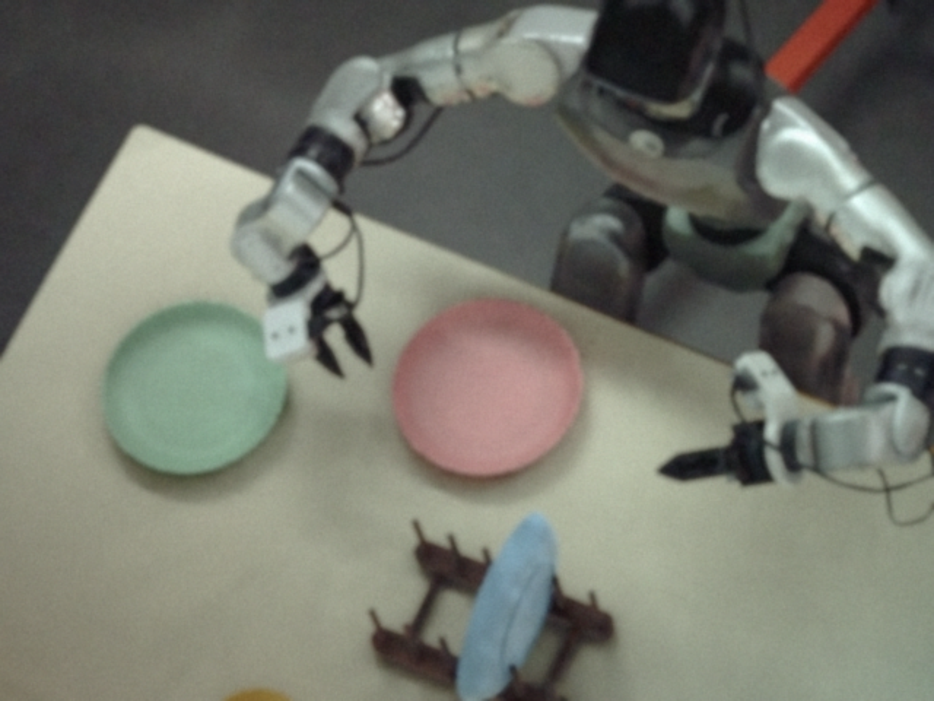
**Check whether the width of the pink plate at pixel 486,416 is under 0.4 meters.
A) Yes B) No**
A

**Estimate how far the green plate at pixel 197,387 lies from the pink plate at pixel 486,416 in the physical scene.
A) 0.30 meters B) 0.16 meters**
A

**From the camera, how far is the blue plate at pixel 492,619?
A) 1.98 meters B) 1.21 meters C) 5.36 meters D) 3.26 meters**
D

